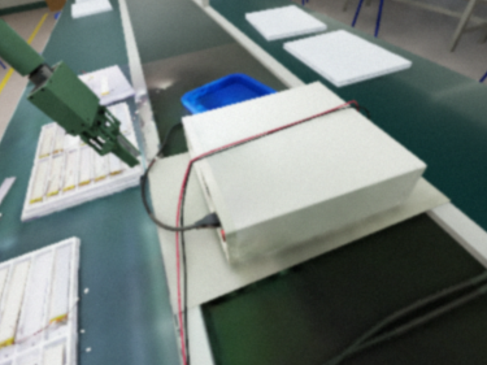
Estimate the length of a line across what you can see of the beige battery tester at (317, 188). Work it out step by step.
True size ≈ 18.6 cm
Endpoints: (295, 124), (332, 228)
Apparent size = √((332 - 295)² + (228 - 124)²) = 110 px
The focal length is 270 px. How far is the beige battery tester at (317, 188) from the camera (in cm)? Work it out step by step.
Distance = focal length × true size / apparent size = 270 × 18.6 / 110 = 45.7 cm
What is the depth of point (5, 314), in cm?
39.6
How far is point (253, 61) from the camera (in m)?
0.990
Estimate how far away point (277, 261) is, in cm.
42.5
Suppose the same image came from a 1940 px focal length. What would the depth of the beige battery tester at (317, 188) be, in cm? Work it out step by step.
Distance = focal length × true size / apparent size = 1940 × 18.6 / 110 = 328.0 cm
